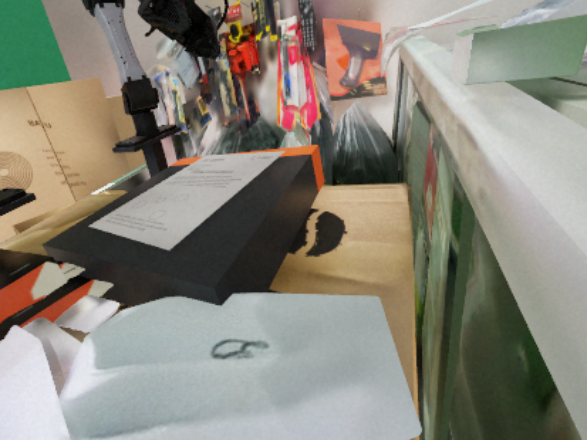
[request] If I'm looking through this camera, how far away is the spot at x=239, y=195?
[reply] 194 mm
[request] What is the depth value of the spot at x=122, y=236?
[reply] 167 mm
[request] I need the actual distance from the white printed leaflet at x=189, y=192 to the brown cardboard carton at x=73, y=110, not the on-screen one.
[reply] 1210 mm
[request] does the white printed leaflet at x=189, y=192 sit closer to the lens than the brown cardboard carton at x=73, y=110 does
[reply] yes
